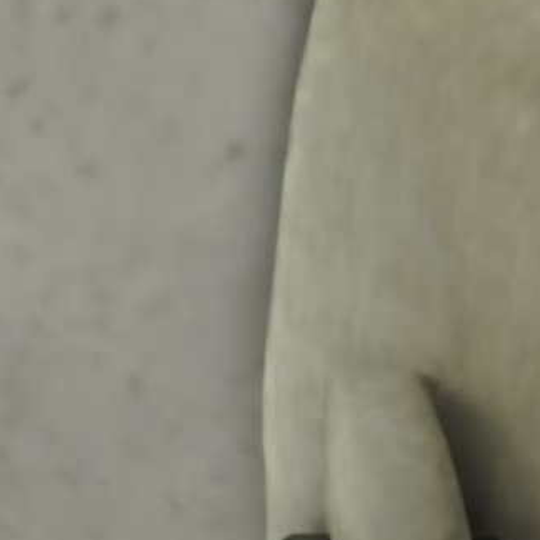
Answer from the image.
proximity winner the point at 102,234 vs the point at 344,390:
The point at 344,390.
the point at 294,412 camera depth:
3.0 inches.
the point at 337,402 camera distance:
2.7 inches.
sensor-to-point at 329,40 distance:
2.9 inches.
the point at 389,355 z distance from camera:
2.8 inches.
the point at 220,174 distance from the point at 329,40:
0.9 inches.
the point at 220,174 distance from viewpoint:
3.5 inches.
